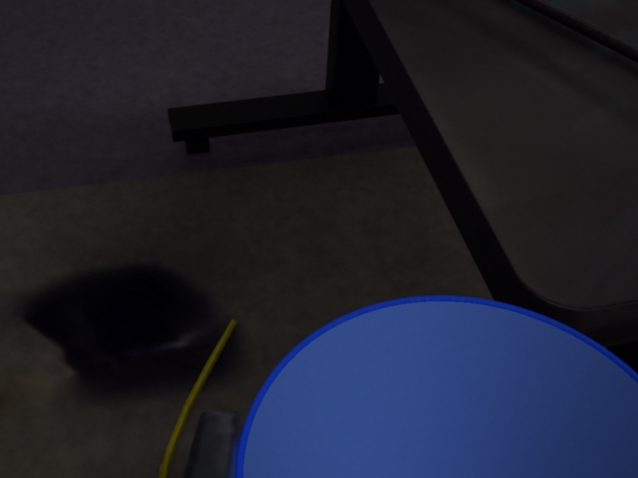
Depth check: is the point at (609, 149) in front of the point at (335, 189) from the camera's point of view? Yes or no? Yes.
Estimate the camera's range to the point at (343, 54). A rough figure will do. 1.4 metres.
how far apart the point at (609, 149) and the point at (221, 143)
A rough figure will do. 1.3 metres.
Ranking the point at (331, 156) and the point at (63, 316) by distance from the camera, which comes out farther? The point at (331, 156).
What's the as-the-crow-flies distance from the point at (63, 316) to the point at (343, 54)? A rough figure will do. 0.6 metres.
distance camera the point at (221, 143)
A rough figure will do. 1.5 metres.
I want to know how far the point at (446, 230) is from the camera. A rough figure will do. 1.4 metres.
